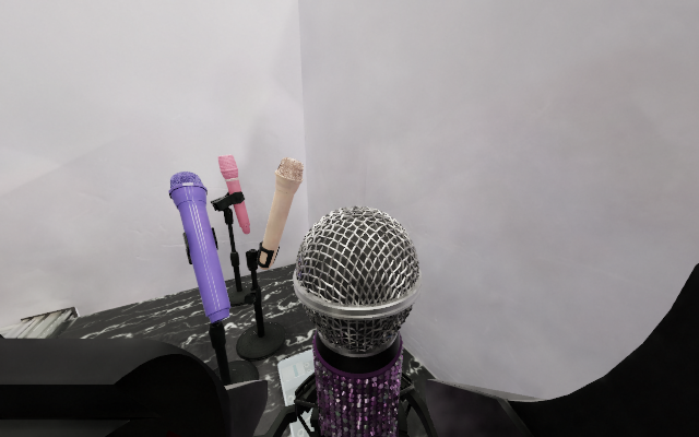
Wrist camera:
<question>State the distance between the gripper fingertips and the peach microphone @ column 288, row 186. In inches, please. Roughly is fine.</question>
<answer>13</answer>
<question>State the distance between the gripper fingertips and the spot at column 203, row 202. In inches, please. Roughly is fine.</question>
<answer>14</answer>
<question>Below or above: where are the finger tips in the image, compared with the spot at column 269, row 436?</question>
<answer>above</answer>
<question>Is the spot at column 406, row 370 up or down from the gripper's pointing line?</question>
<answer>down</answer>
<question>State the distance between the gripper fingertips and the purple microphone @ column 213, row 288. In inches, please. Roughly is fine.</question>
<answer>10</answer>
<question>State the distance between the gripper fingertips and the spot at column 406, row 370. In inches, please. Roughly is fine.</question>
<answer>18</answer>
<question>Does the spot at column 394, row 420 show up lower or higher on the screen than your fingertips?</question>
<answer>lower</answer>
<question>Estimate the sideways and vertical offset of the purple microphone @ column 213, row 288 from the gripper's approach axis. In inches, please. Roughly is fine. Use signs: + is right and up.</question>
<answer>[-7, -2]</answer>
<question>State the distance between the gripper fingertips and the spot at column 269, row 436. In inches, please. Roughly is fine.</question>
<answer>3</answer>
